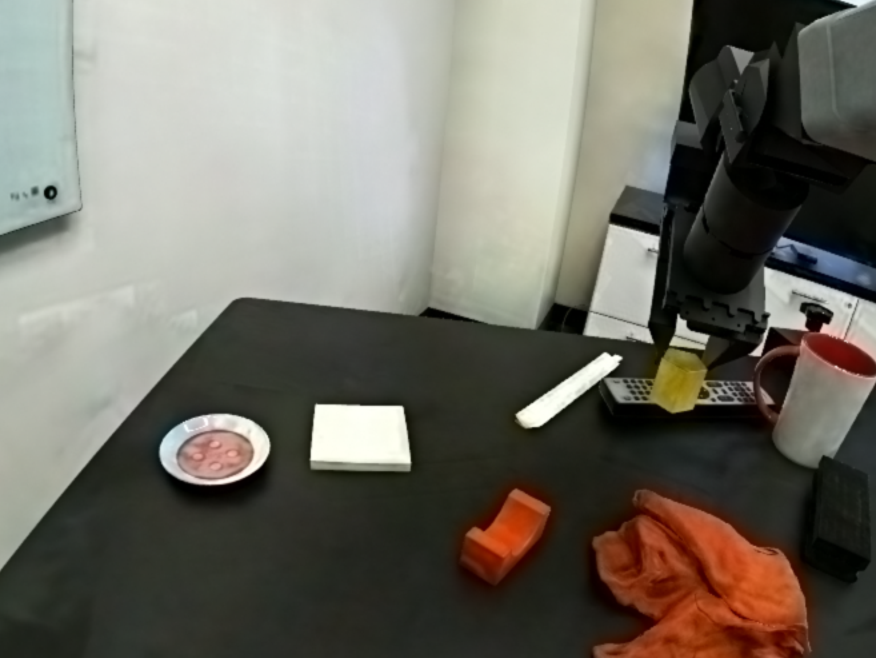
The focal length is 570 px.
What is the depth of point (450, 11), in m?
1.881
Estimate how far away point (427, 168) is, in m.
2.076
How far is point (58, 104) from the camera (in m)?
0.726
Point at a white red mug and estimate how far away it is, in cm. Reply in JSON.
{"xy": [828, 387], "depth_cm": 38.8}
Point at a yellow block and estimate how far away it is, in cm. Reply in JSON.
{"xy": [680, 383], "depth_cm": 39.8}
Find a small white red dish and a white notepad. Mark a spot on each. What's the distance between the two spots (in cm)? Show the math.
Small white red dish: pixel (234, 443), depth ≈ 44.1 cm
White notepad: pixel (367, 438), depth ≈ 45.0 cm
Difference across the image ≈ 10.8 cm
Depth difference = 45.0 − 44.1 = 0.9 cm
Distance = √(difference across the image² + depth difference²) = √(10.8² + 0.9²) = 10.8 cm
